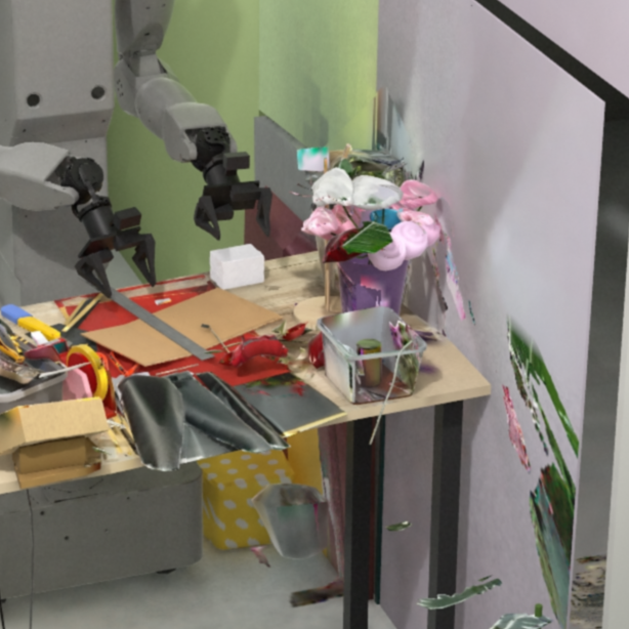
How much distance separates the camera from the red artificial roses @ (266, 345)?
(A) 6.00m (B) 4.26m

B

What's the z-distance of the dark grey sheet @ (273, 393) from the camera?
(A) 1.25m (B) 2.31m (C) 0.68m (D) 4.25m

D

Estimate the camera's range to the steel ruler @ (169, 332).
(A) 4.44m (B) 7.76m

A

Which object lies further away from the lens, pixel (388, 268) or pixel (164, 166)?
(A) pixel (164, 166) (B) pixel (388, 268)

A

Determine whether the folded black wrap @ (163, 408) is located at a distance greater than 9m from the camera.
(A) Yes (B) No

B

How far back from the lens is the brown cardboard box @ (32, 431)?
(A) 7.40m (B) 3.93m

B

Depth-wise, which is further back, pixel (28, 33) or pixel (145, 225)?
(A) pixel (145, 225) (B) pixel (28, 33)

A

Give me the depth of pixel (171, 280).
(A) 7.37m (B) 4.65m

B

